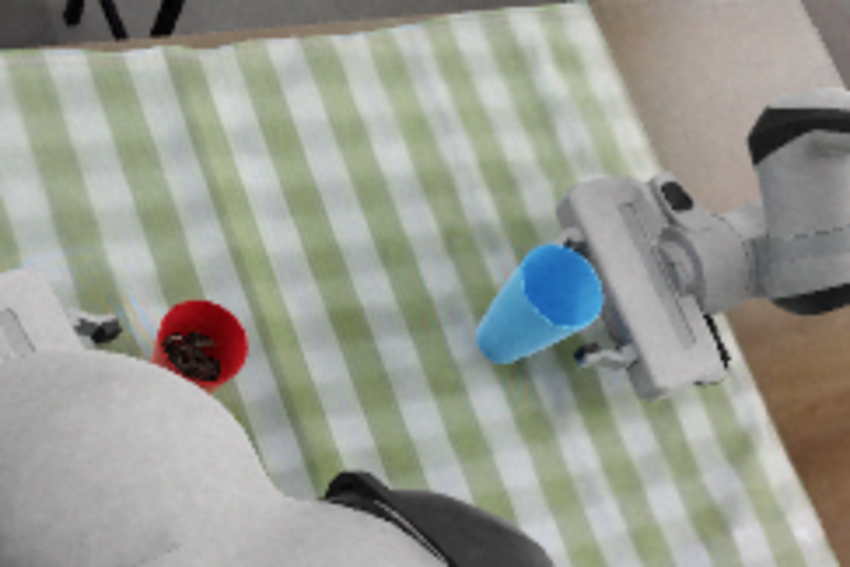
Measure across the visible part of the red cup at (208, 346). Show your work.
Actual size: about 6.9 cm
Endpoints: (161, 320), (244, 367)
Size in the image = sqrt((244 - 161)^2 + (367 - 320)^2) = 95 px
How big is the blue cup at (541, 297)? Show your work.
Actual size: about 11.4 cm
Endpoints: (476, 330), (594, 271)
Size in the image = sqrt((594 - 476)^2 + (330 - 271)^2) = 132 px
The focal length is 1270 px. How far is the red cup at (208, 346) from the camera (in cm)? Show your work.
Distance = focal length * actual size / size in the image = 1270 * 6.9 / 95 = 92.2 cm
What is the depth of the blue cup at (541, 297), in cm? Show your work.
Distance = focal length * actual size / size in the image = 1270 * 11.4 / 132 = 109.7 cm
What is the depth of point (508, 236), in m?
1.17
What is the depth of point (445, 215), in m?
1.15
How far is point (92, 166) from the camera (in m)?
1.03
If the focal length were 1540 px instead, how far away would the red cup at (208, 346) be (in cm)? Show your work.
Distance = focal length * actual size / size in the image = 1540 * 6.9 / 95 = 111.9 cm
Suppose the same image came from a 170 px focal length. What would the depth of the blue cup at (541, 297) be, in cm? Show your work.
Distance = focal length * actual size / size in the image = 170 * 11.4 / 132 = 14.7 cm
